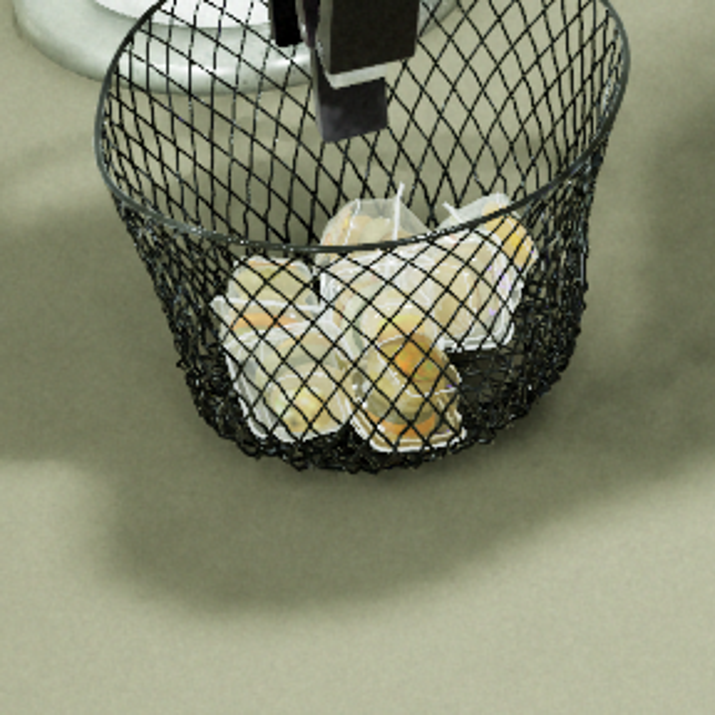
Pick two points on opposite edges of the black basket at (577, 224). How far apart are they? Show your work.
True span ≈ 14.7 cm
Edge pixels: (132, 237), (588, 237)
Apparent span = 588 - 132 = 456 px
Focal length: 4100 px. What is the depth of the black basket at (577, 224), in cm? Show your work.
Depth = focal length * true span / apparent span = 4100 * 14.7 / 456 = 132.2 cm
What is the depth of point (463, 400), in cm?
135.6
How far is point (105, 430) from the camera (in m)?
1.35
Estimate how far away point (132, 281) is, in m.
1.43
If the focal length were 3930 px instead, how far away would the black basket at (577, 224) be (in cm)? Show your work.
Depth = focal length * true span / apparent span = 3930 * 14.7 / 456 = 126.7 cm
